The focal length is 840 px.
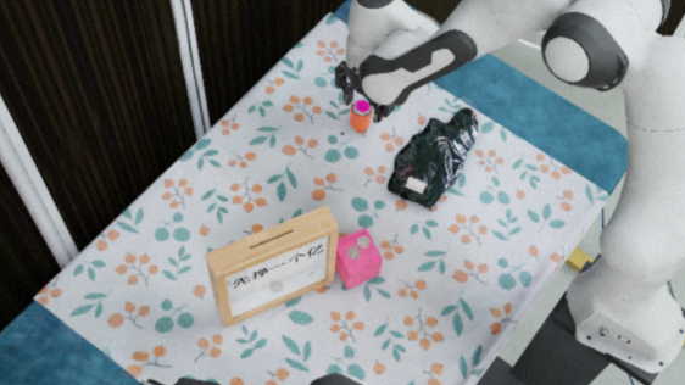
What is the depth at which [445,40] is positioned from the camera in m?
1.303

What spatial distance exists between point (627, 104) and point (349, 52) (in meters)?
0.552

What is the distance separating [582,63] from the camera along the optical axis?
112.5 centimetres

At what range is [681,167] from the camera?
3.897ft

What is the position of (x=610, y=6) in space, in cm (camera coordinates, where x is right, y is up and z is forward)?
(35.8, 24.8, 113.6)

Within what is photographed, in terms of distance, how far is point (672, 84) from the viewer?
1126mm

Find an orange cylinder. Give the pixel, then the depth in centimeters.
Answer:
(362, 118), 173.7 centimeters

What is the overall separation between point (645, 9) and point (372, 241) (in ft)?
2.106

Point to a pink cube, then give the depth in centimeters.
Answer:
[371,268], 155.9 centimeters

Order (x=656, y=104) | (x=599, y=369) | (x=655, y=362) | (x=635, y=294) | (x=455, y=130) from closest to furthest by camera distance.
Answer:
(x=656, y=104), (x=635, y=294), (x=655, y=362), (x=599, y=369), (x=455, y=130)

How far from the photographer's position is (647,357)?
1525 millimetres

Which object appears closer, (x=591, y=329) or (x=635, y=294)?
(x=635, y=294)

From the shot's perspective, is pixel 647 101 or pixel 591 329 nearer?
pixel 647 101

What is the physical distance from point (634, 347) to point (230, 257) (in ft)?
2.433

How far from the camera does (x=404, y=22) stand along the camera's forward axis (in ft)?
4.772

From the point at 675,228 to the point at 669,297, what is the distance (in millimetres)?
334

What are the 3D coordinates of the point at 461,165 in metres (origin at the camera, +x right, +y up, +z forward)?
(0.242, 0.056, 1.723)

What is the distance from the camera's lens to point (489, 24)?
4.165ft

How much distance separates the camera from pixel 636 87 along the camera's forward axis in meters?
1.154
